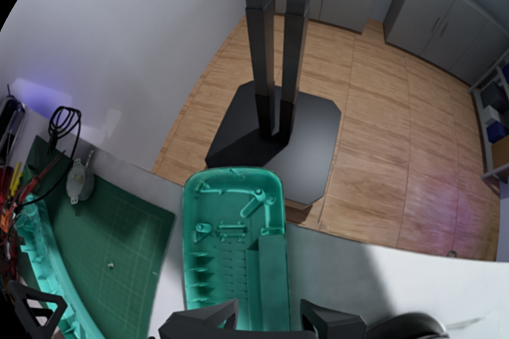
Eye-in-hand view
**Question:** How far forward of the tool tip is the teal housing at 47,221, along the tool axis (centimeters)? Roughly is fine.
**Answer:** 4 centimeters

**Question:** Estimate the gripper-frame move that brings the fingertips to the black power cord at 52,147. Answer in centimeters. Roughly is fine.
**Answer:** 40 centimeters to the left, 15 centimeters up, 7 centimeters forward

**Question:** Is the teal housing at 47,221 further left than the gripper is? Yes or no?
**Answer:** Yes

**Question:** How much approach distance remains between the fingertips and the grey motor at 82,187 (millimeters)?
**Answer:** 41 millimeters

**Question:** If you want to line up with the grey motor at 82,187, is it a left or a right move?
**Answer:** Left

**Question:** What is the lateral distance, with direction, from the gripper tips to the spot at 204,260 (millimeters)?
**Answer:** 67 millimeters to the left

